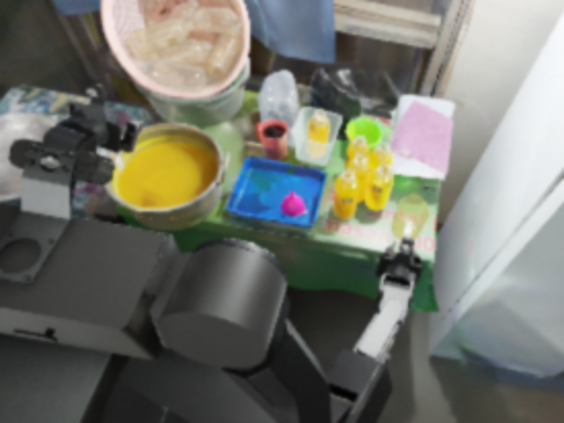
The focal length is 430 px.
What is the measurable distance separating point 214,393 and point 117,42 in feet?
3.475

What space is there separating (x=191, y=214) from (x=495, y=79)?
1.013 m

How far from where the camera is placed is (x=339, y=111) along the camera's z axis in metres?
1.277

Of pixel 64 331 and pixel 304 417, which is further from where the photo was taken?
pixel 304 417

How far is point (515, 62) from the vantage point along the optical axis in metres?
1.227

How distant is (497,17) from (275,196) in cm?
80.9

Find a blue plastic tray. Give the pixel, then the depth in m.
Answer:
(279, 179), 1.267 m

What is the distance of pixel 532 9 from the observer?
108.8cm

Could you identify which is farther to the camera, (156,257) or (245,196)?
(245,196)

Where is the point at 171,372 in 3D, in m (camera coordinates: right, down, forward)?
(-0.336, 0.520, 1.490)

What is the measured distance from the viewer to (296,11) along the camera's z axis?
1256 millimetres

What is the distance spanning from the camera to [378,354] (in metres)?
0.791

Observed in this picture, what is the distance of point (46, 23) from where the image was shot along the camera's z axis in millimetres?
1679

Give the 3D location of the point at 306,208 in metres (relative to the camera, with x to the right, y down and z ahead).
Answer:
(0.079, -0.008, 1.209)

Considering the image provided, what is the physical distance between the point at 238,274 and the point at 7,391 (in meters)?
0.289

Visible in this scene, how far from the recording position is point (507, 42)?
46.63 inches

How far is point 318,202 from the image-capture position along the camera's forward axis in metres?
1.182

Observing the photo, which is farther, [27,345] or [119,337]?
[27,345]
